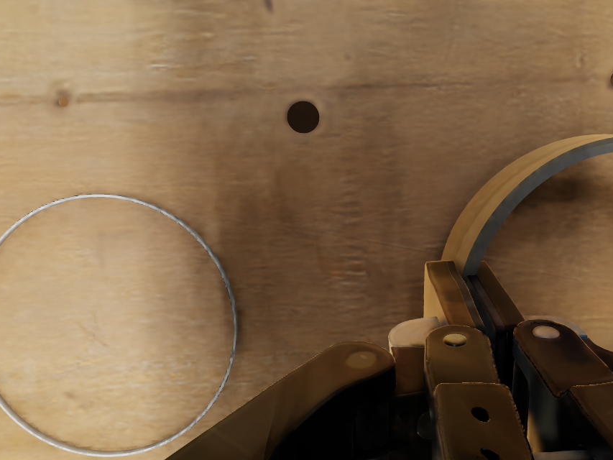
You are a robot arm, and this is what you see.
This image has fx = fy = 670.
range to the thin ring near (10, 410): 0.205 m
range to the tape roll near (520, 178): 0.155 m
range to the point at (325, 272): 0.199 m
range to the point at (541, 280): 0.197 m
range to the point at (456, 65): 0.192 m
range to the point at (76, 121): 0.197 m
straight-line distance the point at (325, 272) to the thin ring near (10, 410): 0.103 m
